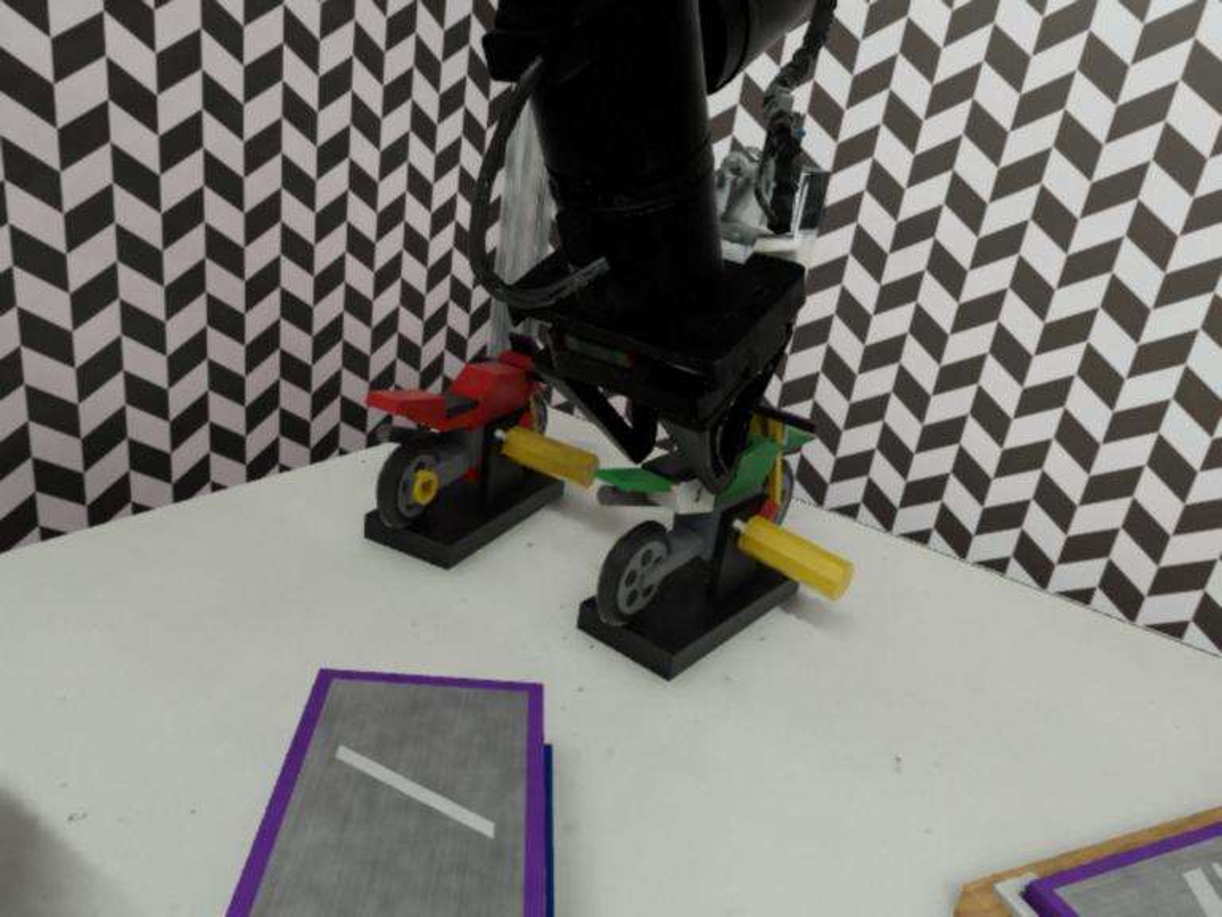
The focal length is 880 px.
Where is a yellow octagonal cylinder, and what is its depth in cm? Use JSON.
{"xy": [764, 537], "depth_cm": 41.5}
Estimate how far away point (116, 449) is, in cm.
50.4
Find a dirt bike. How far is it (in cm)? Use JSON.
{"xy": [769, 438], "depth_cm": 44.3}
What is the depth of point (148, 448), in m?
0.520
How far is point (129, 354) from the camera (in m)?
0.493
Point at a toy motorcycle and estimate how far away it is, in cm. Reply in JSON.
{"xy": [414, 456], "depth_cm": 43.5}
